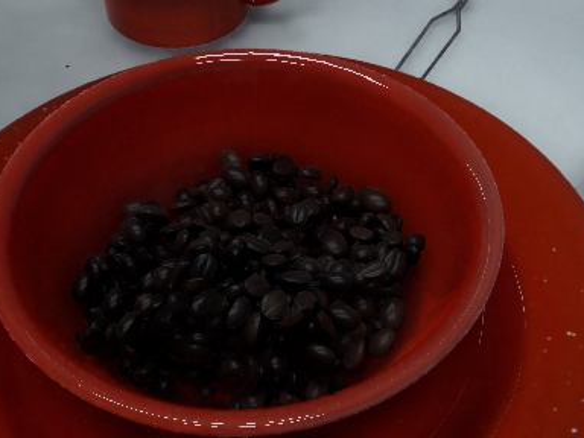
[request] The surface at (x=548, y=210) vs the surface at (x=219, y=12): is the first one farther from the camera? (yes/no)
[reply] No
[request] Give me the depth of the surface at (x=22, y=402). Round it. Tell me briefly.
[reply] 24 cm or so.
[request] Is the surface at (x=315, y=390) more distant from the camera than 30 cm? (yes/no)
[reply] No
[request] In three-dimensional space, how far apart are the surface at (x=22, y=402) and the surface at (x=283, y=370)? Round it. Tell me briefly.
[reply] 9 cm or so.
